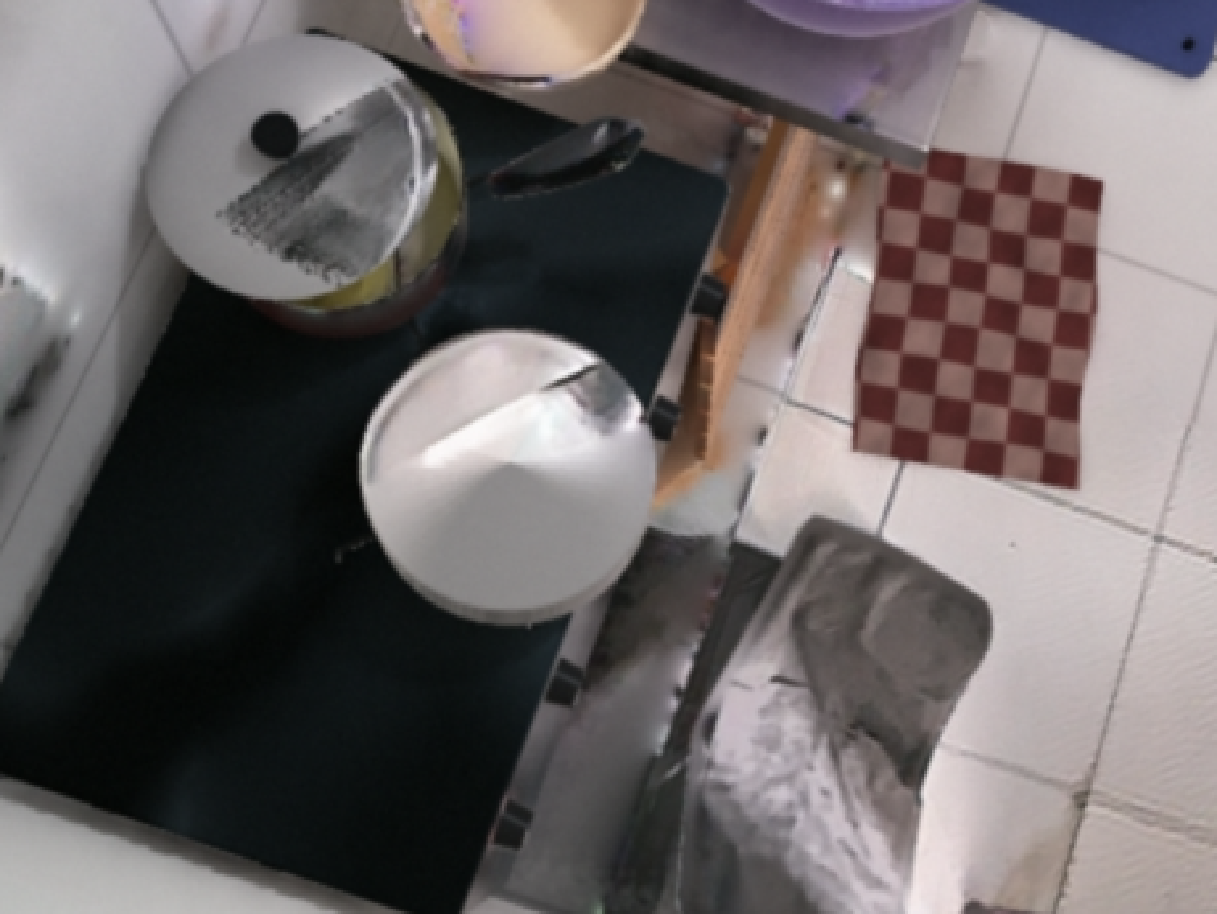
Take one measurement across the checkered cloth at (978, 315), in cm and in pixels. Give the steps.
Physical span: about 33.3 cm
Edges: (868, 301), (1095, 331)
Apparent span = sqrt((1095 - 868)^2 + (331 - 301)^2) = 229 px
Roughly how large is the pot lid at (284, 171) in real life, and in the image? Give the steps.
Physical span: about 19.8 cm
Edges: (190, 266), (393, 63)
Apparent span = sqrt((393 - 190)^2 + (266 - 63)^2) = 287 px
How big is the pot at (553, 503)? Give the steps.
Physical span: about 20.5 cm
Edges: (444, 340), (577, 608)
Apparent span = sqrt((577 - 444)^2 + (608 - 340)^2) = 299 px
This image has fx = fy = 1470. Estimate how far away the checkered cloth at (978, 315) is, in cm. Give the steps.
Depth = focal length * physical span / apparent span = 1470 * 33.3 / 229 = 213.8 cm
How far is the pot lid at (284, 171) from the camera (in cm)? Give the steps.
Depth = focal length * physical span / apparent span = 1470 * 19.8 / 287 = 101.4 cm
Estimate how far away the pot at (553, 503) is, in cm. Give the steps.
Depth = focal length * physical span / apparent span = 1470 * 20.5 / 299 = 100.8 cm
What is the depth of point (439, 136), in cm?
106.6
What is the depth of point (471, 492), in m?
0.983
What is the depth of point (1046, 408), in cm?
208.7
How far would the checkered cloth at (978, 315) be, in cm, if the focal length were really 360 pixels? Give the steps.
Depth = focal length * physical span / apparent span = 360 * 33.3 / 229 = 52.3 cm
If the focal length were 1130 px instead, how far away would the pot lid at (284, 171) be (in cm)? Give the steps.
Depth = focal length * physical span / apparent span = 1130 * 19.8 / 287 = 78.0 cm
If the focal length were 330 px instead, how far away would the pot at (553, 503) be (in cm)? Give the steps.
Depth = focal length * physical span / apparent span = 330 * 20.5 / 299 = 22.6 cm
